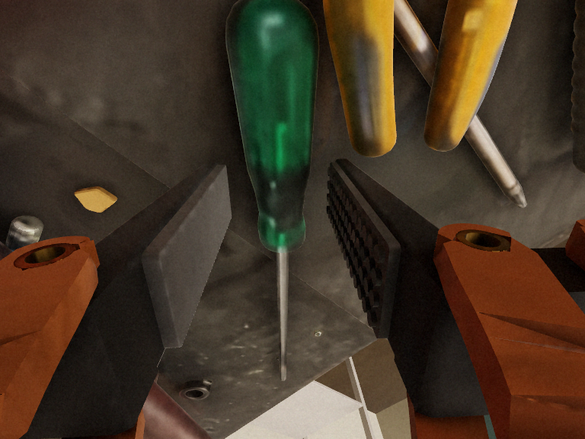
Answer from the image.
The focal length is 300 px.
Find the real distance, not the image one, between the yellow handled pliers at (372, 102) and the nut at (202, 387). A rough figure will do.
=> Approximately 0.22 m
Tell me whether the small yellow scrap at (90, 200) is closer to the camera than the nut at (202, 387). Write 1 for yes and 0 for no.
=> 1
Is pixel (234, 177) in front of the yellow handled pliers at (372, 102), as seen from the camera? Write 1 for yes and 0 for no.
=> 0
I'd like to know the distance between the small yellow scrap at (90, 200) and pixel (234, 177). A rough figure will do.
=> Approximately 0.06 m
